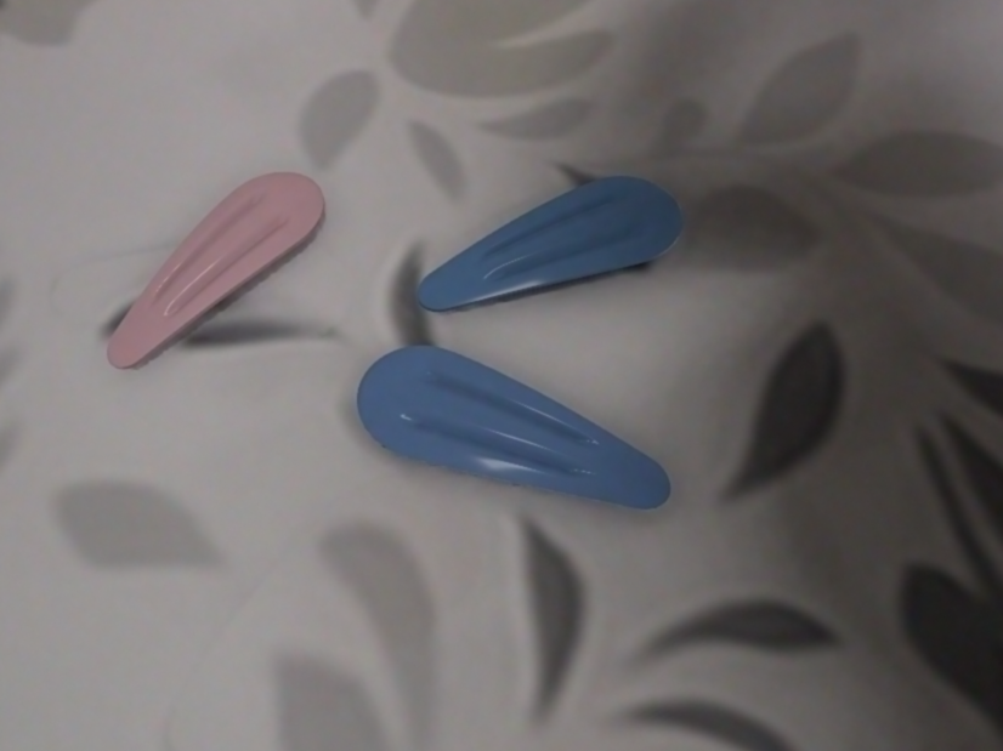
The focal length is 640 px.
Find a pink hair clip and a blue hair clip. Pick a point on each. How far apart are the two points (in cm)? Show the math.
Pink hair clip: pixel (231, 250), depth ~ 10.3 cm
Blue hair clip: pixel (511, 431), depth ~ 8.8 cm
Difference across the image ~ 5.1 cm
Depth difference = 10.3 - 8.8 = 1.5 cm
Distance = sqrt(difference across the image**2 + depth difference**2) = sqrt(5.1**2 + 1.5**2) = 5.3 cm
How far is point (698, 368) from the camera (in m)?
0.094
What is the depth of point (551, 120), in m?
0.114
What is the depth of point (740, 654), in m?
0.080
